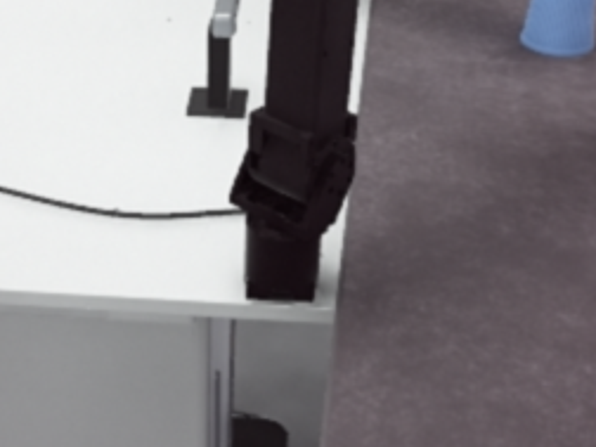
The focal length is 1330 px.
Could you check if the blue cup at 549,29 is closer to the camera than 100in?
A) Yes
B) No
A
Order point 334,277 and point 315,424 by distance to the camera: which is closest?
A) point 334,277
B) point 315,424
A
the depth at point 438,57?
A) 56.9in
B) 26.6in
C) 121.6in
A
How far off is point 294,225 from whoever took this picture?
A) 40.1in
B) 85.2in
A
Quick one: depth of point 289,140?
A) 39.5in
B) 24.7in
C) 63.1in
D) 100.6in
A
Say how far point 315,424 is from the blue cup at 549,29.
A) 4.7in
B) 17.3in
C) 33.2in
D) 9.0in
C
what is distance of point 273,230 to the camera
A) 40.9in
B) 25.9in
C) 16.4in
A
